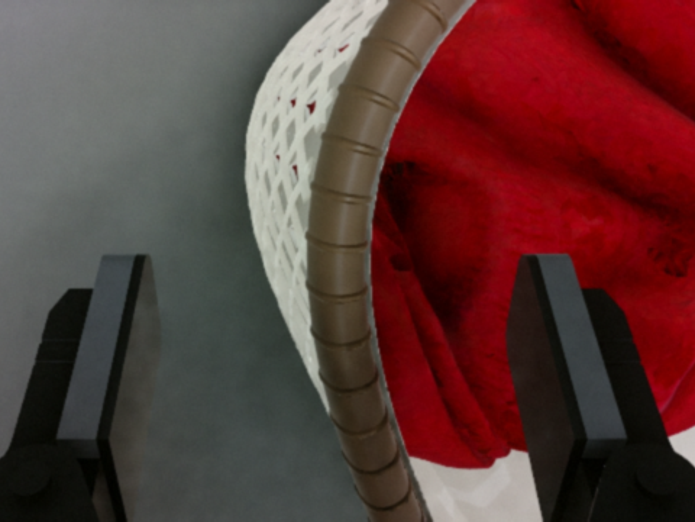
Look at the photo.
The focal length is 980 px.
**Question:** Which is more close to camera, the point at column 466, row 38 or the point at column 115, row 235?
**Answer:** point at column 466, row 38

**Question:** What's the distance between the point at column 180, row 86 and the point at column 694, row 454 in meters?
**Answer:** 0.241

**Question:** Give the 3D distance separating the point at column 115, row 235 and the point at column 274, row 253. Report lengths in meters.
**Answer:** 0.083

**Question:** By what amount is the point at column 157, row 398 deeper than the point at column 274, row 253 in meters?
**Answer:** 0.080

